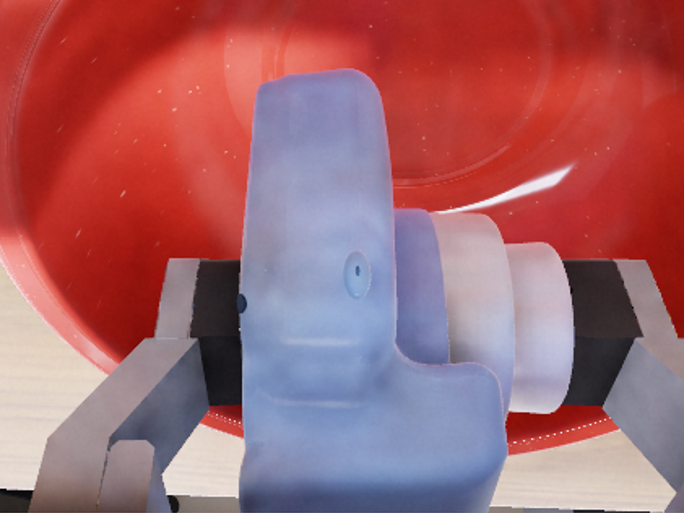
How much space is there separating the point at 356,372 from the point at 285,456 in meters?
0.014

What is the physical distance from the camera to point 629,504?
1.111 ft

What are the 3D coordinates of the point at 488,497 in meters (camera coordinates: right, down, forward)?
(0.018, 0.030, 0.103)

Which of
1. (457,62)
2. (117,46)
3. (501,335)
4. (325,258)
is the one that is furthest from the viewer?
(457,62)

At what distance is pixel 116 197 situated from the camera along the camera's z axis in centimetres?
17.5

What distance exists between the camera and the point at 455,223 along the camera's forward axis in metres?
0.121

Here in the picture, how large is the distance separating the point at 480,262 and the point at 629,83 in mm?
88

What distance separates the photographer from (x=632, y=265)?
0.126 metres

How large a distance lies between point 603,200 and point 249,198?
0.125 meters

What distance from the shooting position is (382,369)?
0.093 metres

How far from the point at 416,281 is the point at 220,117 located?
94 millimetres

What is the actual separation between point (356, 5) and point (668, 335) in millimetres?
93

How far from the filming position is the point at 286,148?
0.329 feet

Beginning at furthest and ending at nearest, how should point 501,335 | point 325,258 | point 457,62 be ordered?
point 457,62, point 501,335, point 325,258

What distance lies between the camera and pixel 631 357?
0.118 m

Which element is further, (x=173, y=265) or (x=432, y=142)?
(x=432, y=142)

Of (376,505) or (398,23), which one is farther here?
(398,23)

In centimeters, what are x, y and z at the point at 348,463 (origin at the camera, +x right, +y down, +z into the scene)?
(0.1, 2.4, 9.5)

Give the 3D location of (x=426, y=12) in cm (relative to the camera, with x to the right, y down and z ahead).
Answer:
(1.8, -5.2, 16.9)

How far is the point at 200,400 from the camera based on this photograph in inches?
4.80

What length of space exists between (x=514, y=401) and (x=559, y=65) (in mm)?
89

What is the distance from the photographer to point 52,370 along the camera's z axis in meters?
0.273

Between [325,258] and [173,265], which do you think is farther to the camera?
[173,265]
